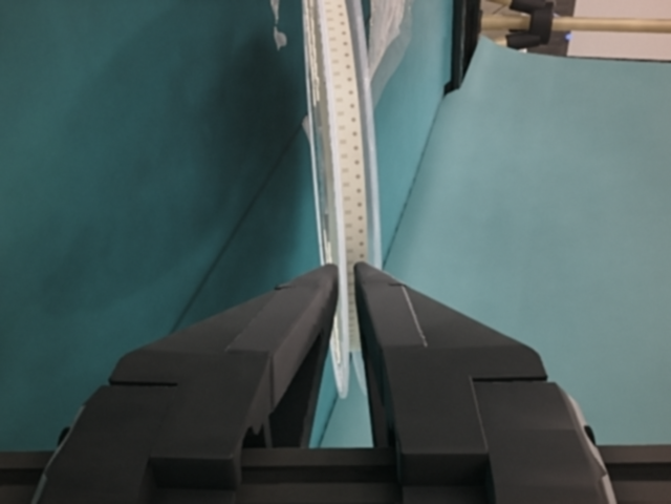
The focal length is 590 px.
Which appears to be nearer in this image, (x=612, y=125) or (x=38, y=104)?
(x=38, y=104)

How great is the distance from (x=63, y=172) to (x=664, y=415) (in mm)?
447

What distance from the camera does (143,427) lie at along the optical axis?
0.265ft

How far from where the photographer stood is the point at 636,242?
56.8cm

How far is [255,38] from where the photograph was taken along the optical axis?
250mm

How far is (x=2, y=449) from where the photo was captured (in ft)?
0.493

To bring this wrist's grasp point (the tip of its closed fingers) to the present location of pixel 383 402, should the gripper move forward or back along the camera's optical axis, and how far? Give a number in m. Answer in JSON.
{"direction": "back", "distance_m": 0.068}

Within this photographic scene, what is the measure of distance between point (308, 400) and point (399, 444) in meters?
0.059

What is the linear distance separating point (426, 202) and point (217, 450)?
554mm

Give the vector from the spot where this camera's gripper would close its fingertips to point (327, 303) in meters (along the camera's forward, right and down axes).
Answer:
(-0.014, -0.004, 0.005)

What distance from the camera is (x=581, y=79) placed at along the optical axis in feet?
2.644

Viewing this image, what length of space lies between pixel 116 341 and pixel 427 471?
140mm

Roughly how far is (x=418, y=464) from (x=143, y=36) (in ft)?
0.514

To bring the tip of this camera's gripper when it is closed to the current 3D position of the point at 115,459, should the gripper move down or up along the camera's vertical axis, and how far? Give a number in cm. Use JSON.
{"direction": "down", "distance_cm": 1.9}

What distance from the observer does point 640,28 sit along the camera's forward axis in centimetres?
105.8

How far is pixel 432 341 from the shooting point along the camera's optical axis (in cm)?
9.5

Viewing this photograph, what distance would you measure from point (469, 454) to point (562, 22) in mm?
1186

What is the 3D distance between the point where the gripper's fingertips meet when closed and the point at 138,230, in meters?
0.074

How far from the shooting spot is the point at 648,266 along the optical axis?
0.544 meters

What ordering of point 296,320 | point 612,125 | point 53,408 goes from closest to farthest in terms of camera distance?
point 296,320 < point 53,408 < point 612,125

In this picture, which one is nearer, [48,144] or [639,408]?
[48,144]

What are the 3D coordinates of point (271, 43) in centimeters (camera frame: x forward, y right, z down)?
(26.5, -2.9, -9.4)

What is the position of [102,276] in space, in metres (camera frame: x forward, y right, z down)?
(0.178, -0.070, 0.007)

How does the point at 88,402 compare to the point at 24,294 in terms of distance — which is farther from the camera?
the point at 24,294

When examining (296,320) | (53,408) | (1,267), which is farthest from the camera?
(53,408)

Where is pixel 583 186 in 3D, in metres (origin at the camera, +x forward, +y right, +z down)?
(0.637, 0.268, -0.071)

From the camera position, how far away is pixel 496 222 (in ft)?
1.977
